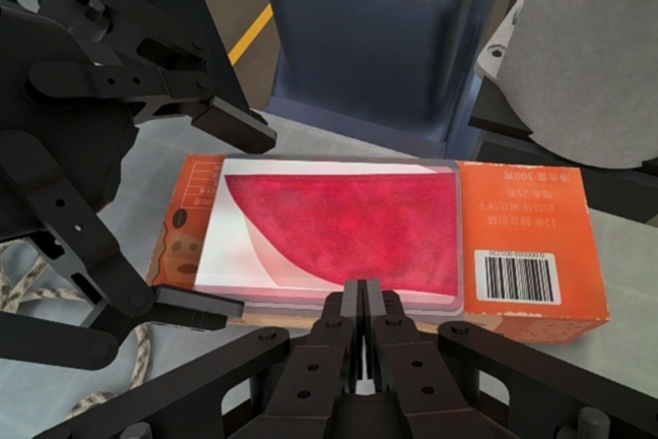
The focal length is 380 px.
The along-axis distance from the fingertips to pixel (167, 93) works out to 21 mm.
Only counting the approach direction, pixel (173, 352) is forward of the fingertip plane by 67 mm.
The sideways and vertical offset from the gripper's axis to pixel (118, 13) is 96 mm to the left and 114 mm up.
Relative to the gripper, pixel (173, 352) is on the left.
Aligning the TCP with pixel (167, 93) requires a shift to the left.
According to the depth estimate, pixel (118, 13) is 151 mm from the camera.
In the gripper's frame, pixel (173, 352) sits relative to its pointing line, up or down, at 56 mm down.
